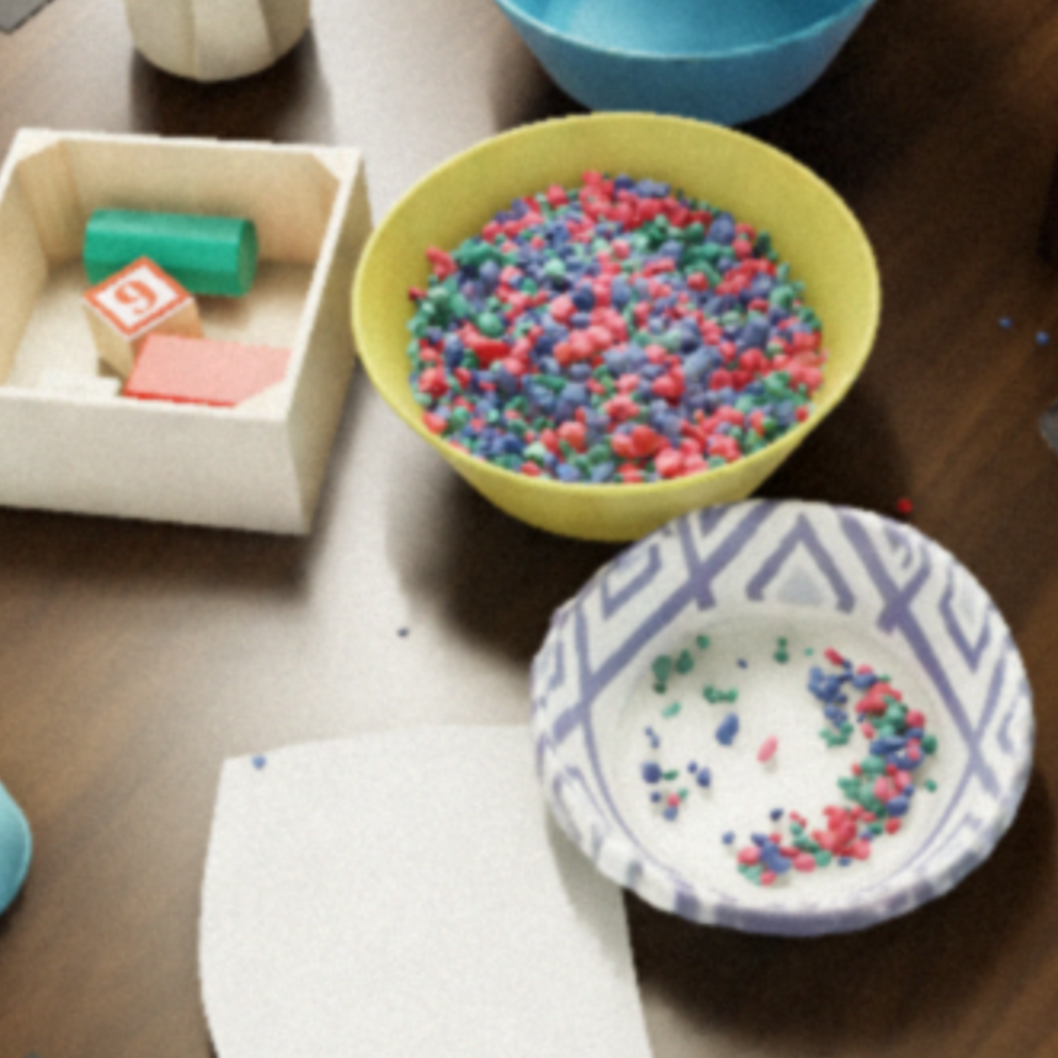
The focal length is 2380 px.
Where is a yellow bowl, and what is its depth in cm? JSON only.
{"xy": [746, 180], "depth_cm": 84.7}
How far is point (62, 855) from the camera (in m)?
0.756
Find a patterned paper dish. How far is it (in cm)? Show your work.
Pixel: (752, 560)
Endpoints: (530, 717), (1032, 717)
Size in pixels = 1032 − 530 = 502 px
True size ≈ 14.9 cm
Distance from the camera = focal length × true size ÷ size in pixels = 2380 × 14.9 ÷ 502 = 70.6 cm
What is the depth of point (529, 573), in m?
0.810
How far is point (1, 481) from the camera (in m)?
0.842
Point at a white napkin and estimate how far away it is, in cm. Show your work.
Pixel: (369, 890)
Endpoints: (202, 922), (625, 922)
Size in pixels = 625 − 202 = 423 px
True size ≈ 12.8 cm
Distance from the camera = focal length × true size ÷ size in pixels = 2380 × 12.8 ÷ 423 = 72.0 cm
